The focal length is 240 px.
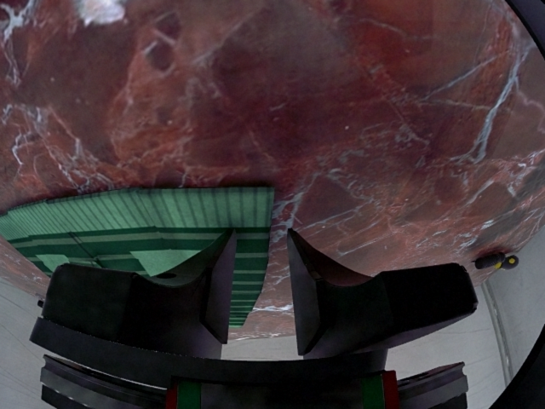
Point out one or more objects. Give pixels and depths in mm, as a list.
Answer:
- black screwdriver [490, 261]: 240 mm

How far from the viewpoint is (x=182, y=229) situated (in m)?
0.142

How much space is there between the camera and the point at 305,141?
0.103 metres

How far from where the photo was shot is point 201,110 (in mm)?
88

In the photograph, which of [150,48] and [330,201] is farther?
[330,201]

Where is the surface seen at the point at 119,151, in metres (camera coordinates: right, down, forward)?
(-0.073, -0.025, 0.098)

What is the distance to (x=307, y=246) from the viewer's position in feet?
0.365

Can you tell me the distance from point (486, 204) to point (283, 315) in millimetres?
312

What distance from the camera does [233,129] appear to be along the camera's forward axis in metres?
0.097

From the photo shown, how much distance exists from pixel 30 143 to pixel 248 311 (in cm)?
29.7

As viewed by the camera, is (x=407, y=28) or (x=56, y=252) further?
(x=56, y=252)

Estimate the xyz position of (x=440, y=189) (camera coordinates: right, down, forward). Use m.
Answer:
(0.112, -0.010, 0.134)

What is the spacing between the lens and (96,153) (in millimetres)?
97

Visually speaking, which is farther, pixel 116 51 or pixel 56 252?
pixel 56 252

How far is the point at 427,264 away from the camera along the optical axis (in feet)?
0.787

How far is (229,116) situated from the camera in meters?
0.091

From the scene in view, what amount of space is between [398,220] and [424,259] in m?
0.112

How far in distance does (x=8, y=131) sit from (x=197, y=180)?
12.2 cm
